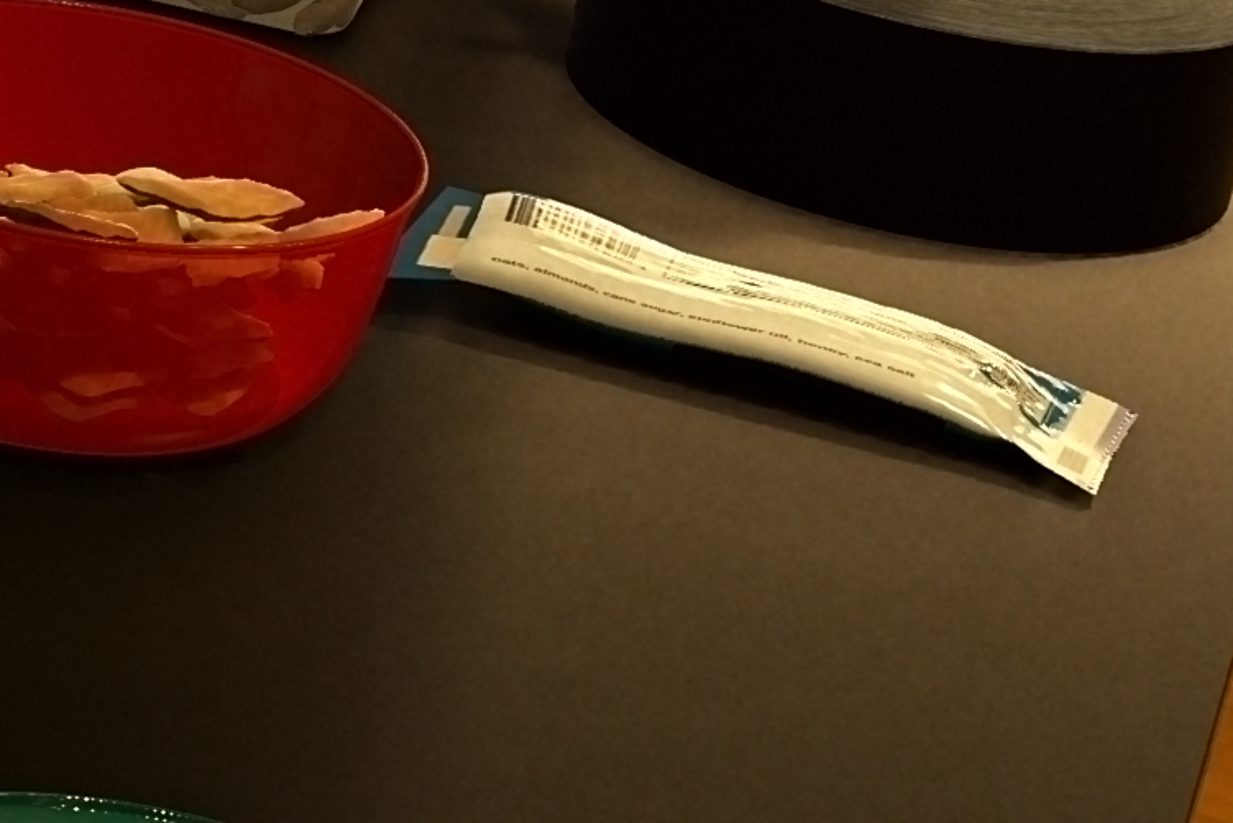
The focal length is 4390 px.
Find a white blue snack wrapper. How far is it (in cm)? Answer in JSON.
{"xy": [559, 271], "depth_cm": 82.7}
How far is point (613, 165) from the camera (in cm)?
94.0
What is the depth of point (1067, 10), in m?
0.94
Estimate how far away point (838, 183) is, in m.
0.93
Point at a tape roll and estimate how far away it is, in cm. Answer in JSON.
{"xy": [726, 27], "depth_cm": 93.4}
